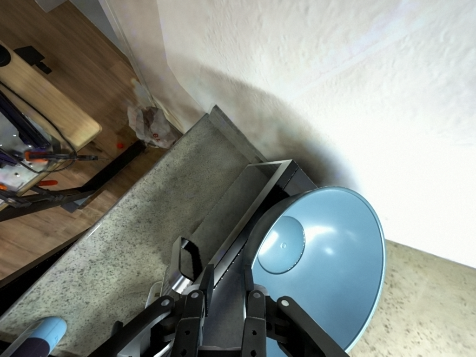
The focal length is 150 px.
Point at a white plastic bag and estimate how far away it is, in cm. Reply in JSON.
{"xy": [158, 126], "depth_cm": 98.5}
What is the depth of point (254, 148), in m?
0.506
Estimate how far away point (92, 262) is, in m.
0.445
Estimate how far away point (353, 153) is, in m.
0.264
